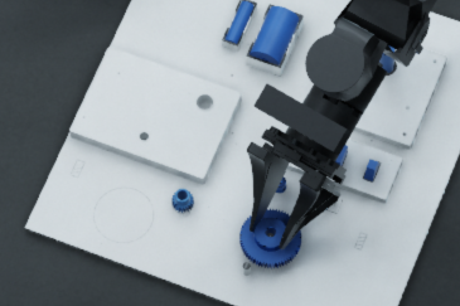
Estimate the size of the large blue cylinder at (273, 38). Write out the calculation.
Actual size ~ 6.0 cm
Edge pixels: (264, 60), (286, 9)
Size in the image = sqrt((286 - 264)**2 + (60 - 9)**2) = 56 px
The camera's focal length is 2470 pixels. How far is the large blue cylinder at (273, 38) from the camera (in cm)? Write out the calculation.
Depth = focal length * actual size / size in the image = 2470 * 6.0 / 56 = 264.6 cm
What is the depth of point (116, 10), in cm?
263.3
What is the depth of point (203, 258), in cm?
250.8
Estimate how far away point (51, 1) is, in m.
2.642
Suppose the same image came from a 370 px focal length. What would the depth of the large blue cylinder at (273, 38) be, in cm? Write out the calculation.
Depth = focal length * actual size / size in the image = 370 * 6.0 / 56 = 39.6 cm
